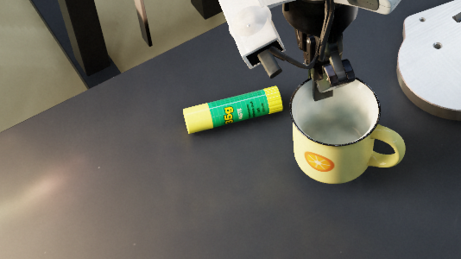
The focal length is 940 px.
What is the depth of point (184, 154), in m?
1.085
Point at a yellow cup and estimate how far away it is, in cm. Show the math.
Pixel: (348, 148)
Opposite edges: (293, 141), (380, 112)
Size in pixels = sqrt((380 - 293)^2 + (141 - 112)^2) = 92 px
Actual size ≈ 9.8 cm
Depth = focal length * actual size / size in pixels = 940 * 9.8 / 92 = 100.1 cm
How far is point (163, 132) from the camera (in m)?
1.108
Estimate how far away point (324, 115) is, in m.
1.056
